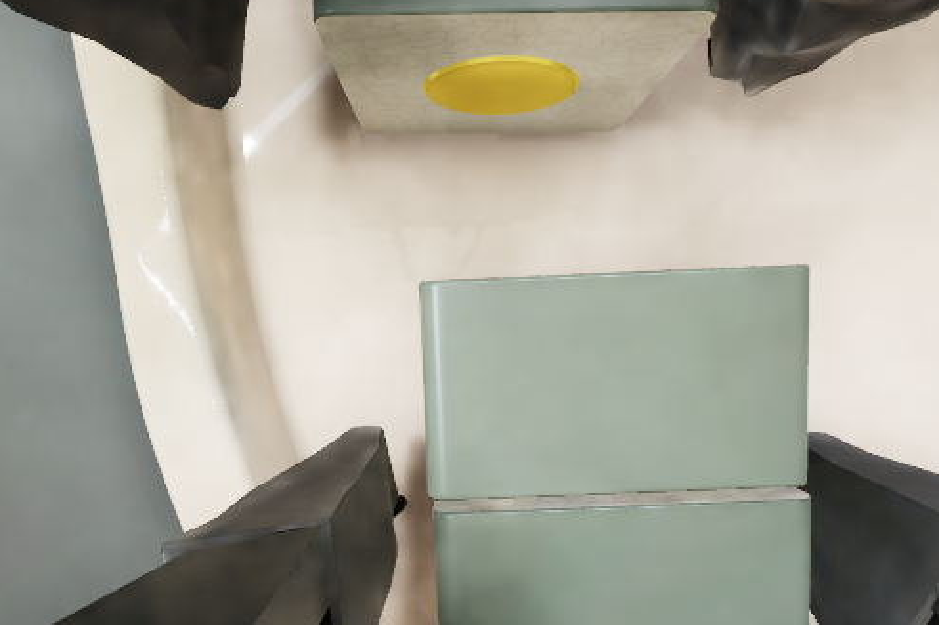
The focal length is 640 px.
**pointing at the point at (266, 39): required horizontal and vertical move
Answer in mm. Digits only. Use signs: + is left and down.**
(45, -57)

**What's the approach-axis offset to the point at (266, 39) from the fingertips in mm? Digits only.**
26

